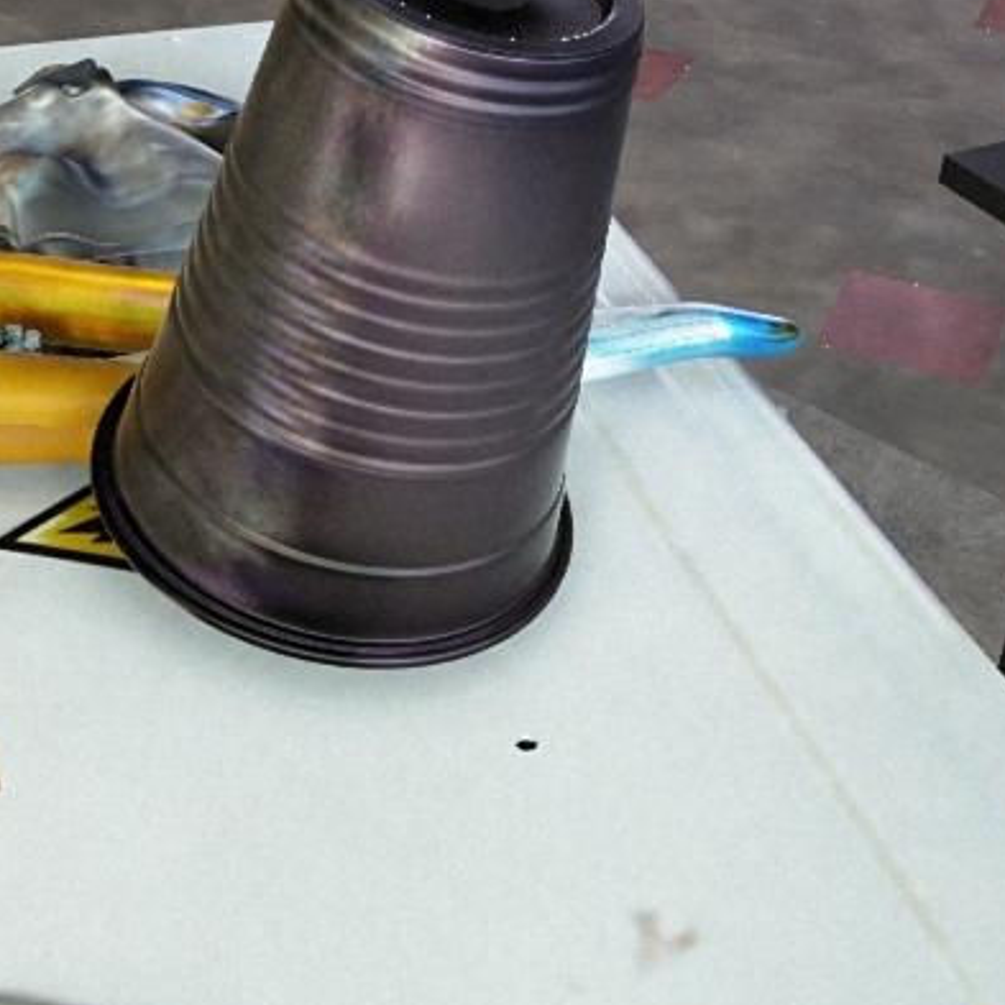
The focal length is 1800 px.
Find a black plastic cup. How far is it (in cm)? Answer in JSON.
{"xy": [425, 31], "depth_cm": 21.9}
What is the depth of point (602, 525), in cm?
30.8
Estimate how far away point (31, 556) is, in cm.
29.2
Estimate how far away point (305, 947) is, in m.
0.227
